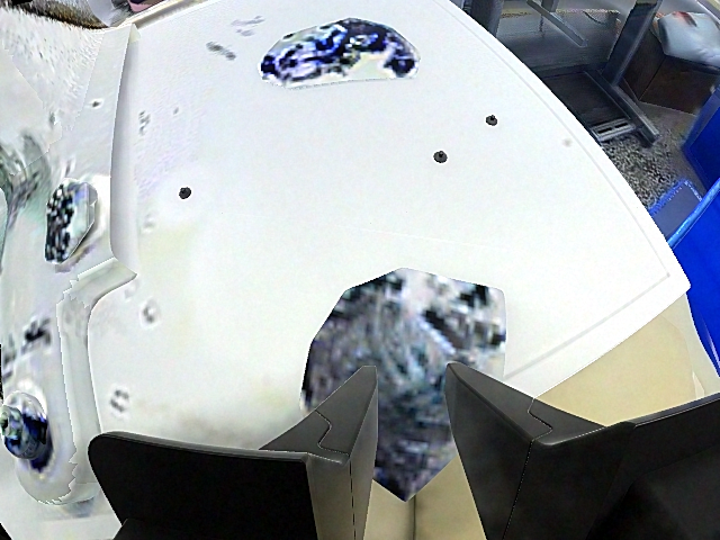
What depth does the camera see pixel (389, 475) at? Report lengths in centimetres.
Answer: 11.9 centimeters
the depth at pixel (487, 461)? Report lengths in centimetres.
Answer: 6.9 centimeters
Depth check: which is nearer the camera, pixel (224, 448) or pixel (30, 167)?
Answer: pixel (224, 448)
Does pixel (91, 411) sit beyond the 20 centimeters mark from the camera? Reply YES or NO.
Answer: NO
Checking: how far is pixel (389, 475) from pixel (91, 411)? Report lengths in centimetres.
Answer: 12.8 centimeters
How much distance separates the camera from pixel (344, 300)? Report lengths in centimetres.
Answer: 14.6 centimeters
